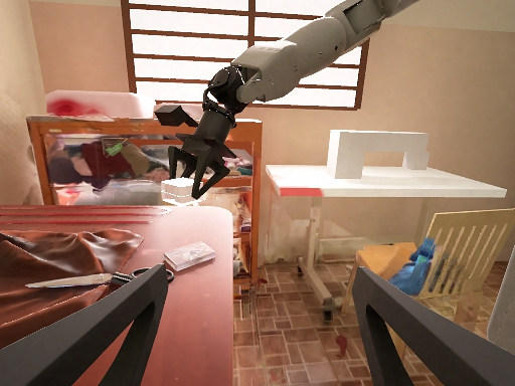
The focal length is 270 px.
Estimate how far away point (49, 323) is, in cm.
32.2
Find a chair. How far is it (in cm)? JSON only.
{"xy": [458, 220], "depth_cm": 97.0}
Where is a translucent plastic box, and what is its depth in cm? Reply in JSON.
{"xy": [180, 186], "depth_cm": 43.2}
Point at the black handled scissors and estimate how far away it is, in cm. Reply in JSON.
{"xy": [67, 282], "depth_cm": 39.3}
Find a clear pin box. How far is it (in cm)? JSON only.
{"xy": [206, 253], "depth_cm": 48.3}
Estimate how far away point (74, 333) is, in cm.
6.4
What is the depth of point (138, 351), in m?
0.093
